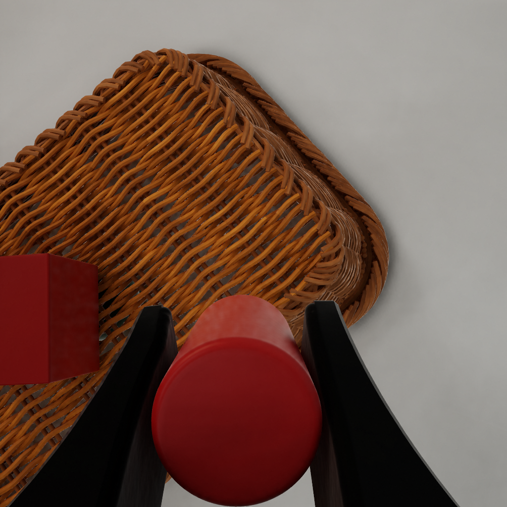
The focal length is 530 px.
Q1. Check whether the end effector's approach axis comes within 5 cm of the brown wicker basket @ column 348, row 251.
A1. No

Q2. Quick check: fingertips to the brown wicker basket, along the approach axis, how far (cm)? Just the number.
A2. 11.2

